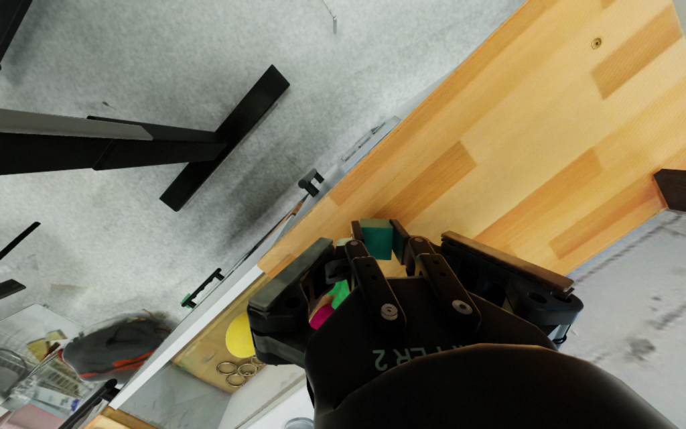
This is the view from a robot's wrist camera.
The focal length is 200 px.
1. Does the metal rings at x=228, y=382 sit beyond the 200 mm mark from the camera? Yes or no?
Yes.
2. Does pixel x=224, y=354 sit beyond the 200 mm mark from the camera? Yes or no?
Yes.
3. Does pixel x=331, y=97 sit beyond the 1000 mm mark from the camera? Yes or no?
No.
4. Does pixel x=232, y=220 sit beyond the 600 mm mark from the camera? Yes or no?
Yes.
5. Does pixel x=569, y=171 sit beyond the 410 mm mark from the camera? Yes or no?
No.
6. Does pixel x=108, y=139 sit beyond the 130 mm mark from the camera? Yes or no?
Yes.
